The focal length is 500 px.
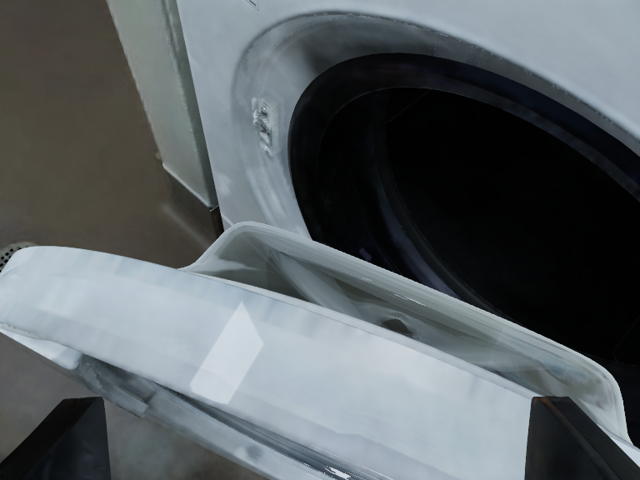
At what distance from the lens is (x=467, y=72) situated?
27.1 centimetres

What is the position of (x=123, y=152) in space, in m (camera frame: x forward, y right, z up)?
(1.161, -0.460, 0.204)

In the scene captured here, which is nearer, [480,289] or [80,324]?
[80,324]

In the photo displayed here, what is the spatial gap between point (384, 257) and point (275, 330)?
0.505m

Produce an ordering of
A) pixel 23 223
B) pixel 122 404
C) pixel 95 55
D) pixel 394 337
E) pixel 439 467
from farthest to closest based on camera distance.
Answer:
pixel 95 55 → pixel 23 223 → pixel 122 404 → pixel 394 337 → pixel 439 467

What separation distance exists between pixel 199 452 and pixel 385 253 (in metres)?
0.516

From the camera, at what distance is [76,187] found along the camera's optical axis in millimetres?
1108

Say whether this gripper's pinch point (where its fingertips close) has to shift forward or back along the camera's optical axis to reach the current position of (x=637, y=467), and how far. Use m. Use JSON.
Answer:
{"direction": "back", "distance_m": 0.038}

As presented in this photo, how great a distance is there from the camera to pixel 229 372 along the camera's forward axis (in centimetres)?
16.1

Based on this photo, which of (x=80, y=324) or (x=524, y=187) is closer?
(x=80, y=324)

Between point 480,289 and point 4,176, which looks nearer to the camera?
point 480,289

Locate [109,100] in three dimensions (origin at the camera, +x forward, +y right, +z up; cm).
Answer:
(123.0, -52.2, 34.6)

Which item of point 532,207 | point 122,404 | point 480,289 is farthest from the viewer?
point 532,207

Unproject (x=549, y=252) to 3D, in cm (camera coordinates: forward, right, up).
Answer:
(77.7, 36.0, -1.9)

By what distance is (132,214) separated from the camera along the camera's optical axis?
1.088m

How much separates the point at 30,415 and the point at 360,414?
3.096 feet

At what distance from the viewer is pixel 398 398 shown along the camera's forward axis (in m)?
0.154

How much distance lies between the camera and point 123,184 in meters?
1.121

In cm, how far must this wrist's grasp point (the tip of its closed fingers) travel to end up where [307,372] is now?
4.5

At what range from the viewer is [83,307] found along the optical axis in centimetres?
19.2

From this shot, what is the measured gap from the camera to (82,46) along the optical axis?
4.287ft

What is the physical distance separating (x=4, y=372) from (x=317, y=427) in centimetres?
98.2

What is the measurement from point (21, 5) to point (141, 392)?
4.481ft

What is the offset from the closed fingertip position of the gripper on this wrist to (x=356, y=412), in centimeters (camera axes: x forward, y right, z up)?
(3.9, 1.2, -1.4)

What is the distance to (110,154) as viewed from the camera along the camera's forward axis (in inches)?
45.51

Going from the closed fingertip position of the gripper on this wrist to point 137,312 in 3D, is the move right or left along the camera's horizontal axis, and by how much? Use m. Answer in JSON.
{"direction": "left", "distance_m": 0.066}

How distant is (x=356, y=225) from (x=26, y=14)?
1.255m
